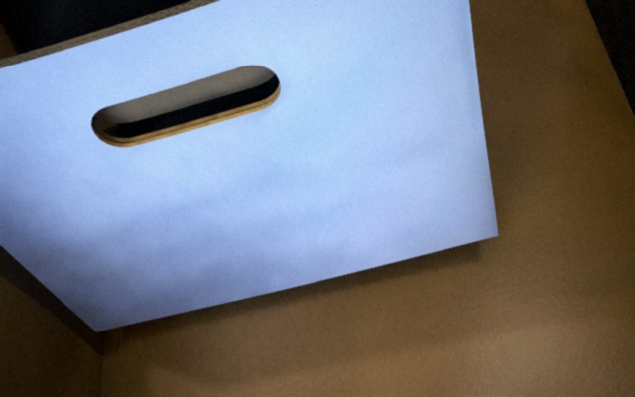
What is the depth value of the point at x=382, y=198?
1: 47.2 centimetres 2: 26.2 centimetres
=> 1
What's the distance to the point at x=12, y=218 from the camera position?
1: 73.2 centimetres 2: 45.0 centimetres
=> 2
How far from the camera would you say the point at x=485, y=64 is?
1: 30.2 centimetres 2: 44.8 centimetres 3: 66.5 centimetres 4: 20.4 centimetres
=> 3
Estimate the camera's range to the point at x=306, y=392.
1: 37.1 centimetres 2: 25.3 centimetres 3: 54.5 centimetres 4: 17.2 centimetres
=> 3
